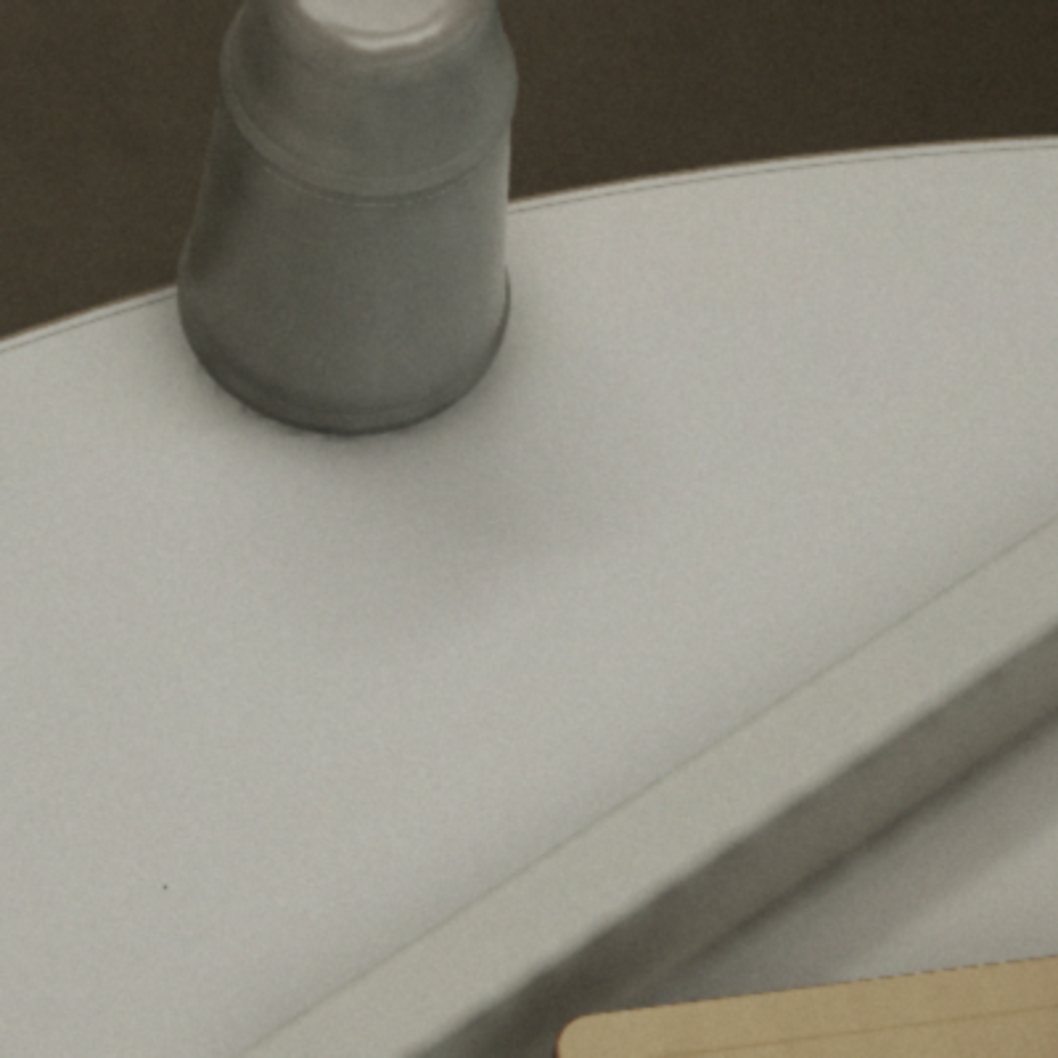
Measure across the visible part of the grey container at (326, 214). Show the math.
Actual span ~ 4.1 cm
Opposite edges: (196, 210), (507, 221)
Span in pixels = sqrt((507 - 196)**2 + (221 - 210)**2) = 311 px
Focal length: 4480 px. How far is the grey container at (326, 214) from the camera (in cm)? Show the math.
Depth = focal length * actual span / span in pixels = 4480 * 4.1 / 311 = 59.1 cm
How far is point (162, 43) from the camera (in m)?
1.555
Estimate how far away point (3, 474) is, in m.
0.592
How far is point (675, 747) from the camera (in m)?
0.580
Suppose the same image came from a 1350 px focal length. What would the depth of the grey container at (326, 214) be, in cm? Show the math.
Depth = focal length * actual span / span in pixels = 1350 * 4.1 / 311 = 17.8 cm
